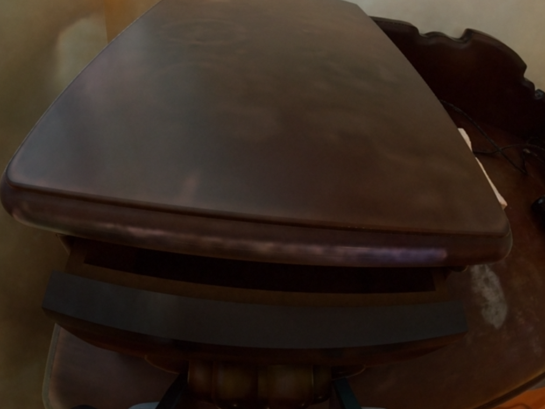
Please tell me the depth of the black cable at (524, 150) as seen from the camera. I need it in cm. 41.4 centimeters
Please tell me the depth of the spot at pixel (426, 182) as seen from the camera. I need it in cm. 11.5 centimeters
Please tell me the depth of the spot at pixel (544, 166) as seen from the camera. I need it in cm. 43.6 centimeters
